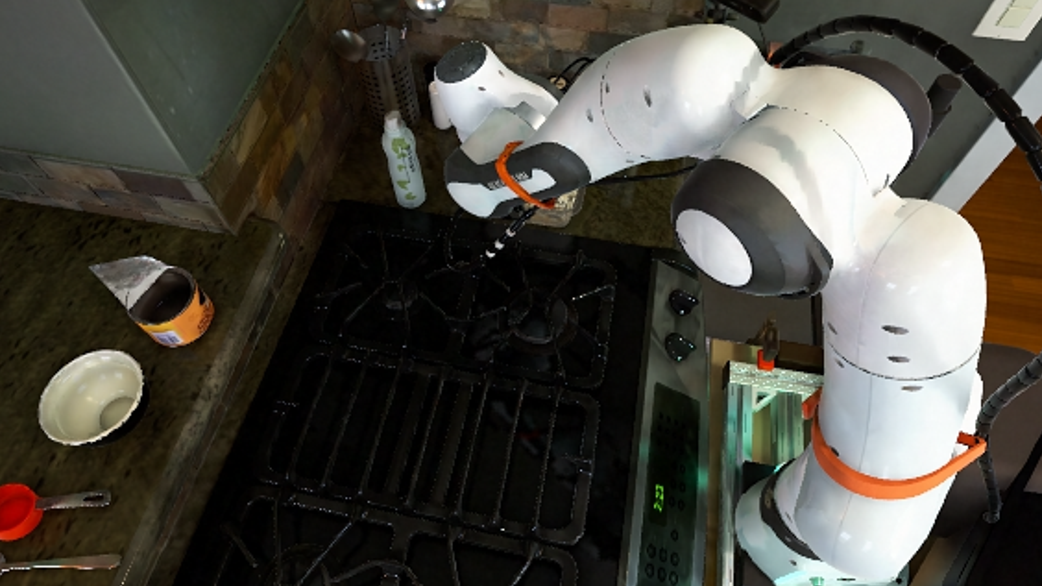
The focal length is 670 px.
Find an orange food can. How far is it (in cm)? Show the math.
Pixel: (145, 280)
Edge pixels: (129, 258), (196, 339)
Size in pixels = √((196 - 129)² + (339 - 258)²) = 105 px
Actual size ≈ 13.2 cm
Depth = focal length · actual size / size in pixels = 670 · 13.2 / 105 = 84.2 cm
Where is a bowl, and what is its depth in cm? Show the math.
Pixel: (96, 381)
Edge pixels: (94, 351), (94, 447)
Size in pixels = 447 - 351 = 96 px
Actual size ≈ 11.2 cm
Depth = focal length · actual size / size in pixels = 670 · 11.2 / 96 = 78.2 cm
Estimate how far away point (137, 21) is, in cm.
71.6
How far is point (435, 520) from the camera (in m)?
0.90
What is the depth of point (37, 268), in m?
0.93
